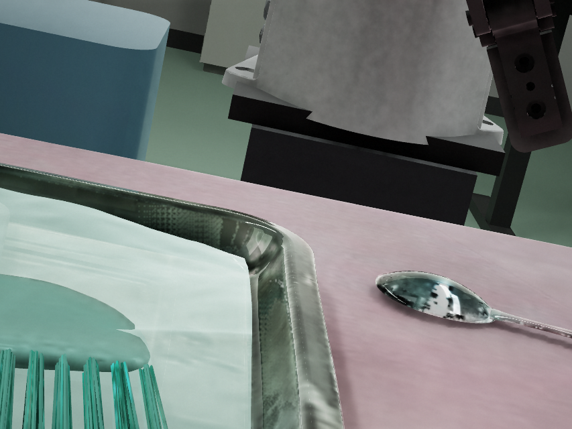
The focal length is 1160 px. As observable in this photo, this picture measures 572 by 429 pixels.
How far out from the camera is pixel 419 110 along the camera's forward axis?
0.704 meters

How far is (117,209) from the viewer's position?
1.474ft

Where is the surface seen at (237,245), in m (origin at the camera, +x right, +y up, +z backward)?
(-0.019, -0.012, -0.449)

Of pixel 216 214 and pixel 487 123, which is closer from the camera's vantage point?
pixel 216 214

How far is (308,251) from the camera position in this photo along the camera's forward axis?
430 millimetres

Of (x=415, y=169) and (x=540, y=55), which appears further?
(x=415, y=169)

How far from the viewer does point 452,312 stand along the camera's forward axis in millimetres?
440

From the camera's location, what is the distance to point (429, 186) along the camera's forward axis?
0.707 metres

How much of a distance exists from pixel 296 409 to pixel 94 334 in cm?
6.7

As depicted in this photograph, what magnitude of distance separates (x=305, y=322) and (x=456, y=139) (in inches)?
14.96

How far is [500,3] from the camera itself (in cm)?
35.8

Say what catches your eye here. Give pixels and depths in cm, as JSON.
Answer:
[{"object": "green brush", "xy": [15, 315], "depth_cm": 33.8}, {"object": "silver spoon", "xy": [460, 299], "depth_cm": 44.6}]

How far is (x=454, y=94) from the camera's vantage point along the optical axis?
719 millimetres

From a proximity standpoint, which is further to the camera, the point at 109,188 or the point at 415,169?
the point at 415,169

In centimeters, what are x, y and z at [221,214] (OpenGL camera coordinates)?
(-2.5, 0.0, -45.2)

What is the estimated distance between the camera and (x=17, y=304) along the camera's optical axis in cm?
34.5

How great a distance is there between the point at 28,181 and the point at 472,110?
1.195 ft

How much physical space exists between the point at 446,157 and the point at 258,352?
0.368m
